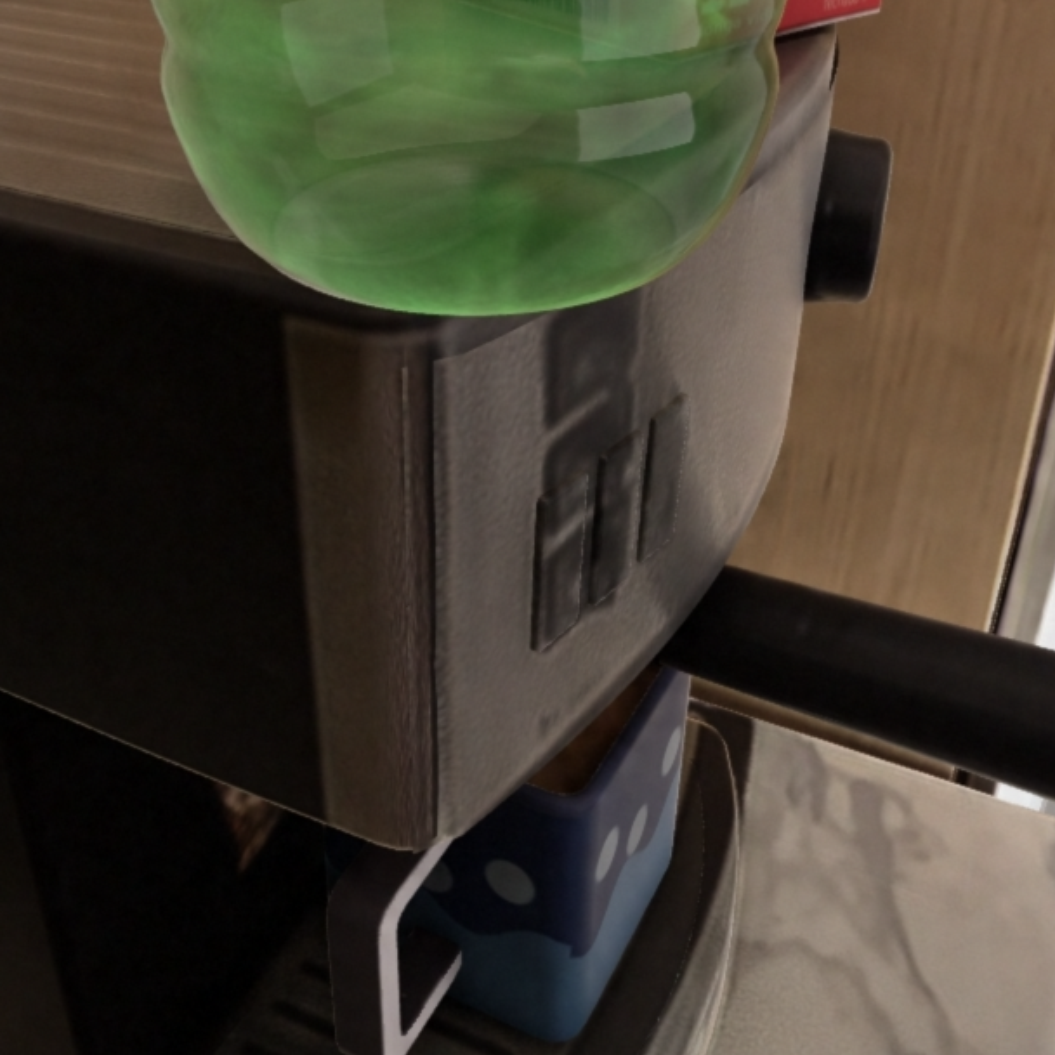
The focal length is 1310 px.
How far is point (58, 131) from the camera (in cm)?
21.9
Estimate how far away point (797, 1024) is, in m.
0.384
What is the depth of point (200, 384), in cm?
18.1
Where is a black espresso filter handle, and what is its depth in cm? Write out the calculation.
Location: (1041, 724)
Edges: (891, 745), (935, 619)
Apparent size = √((935 − 891)² + (745 − 619)²) = 133 px
Physical size ≈ 2.8 cm
Depth = focal length × physical size ÷ apparent size = 1310 × 2.8 ÷ 133 = 27.6 cm
